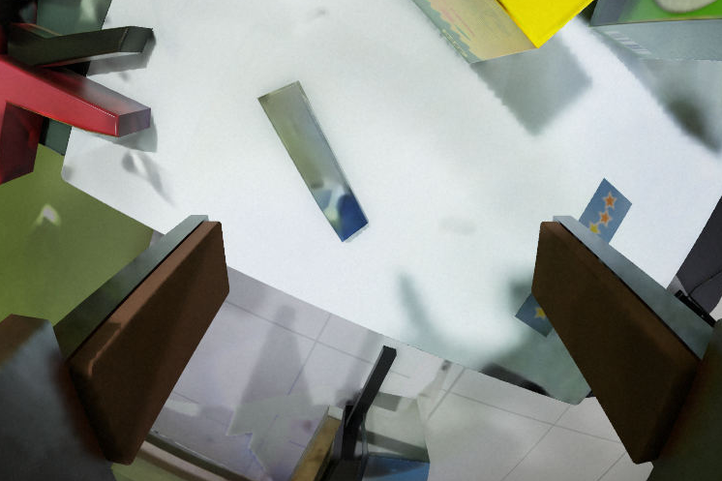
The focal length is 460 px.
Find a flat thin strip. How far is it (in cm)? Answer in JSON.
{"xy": [309, 158], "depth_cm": 25.5}
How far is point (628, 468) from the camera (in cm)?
134.6
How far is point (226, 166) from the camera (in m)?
0.267
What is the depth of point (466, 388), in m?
1.205
